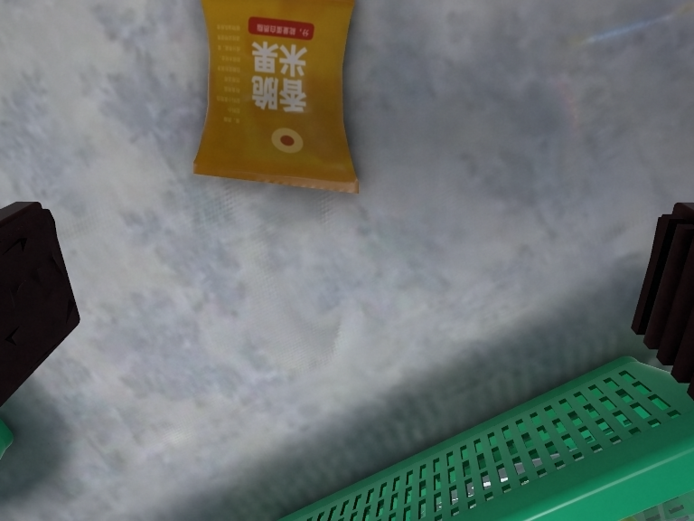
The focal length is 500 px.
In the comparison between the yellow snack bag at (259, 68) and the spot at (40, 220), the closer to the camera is the spot at (40, 220).
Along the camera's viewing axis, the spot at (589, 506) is 14.5 centimeters out.
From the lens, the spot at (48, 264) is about 7.8 centimeters away.
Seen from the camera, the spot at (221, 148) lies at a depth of 21.2 centimeters.
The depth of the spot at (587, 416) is 20.5 centimeters.
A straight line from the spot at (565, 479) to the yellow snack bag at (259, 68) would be 17.8 centimeters long.
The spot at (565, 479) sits 15.0 centimeters from the camera.
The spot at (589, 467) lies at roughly 14.9 centimeters from the camera.
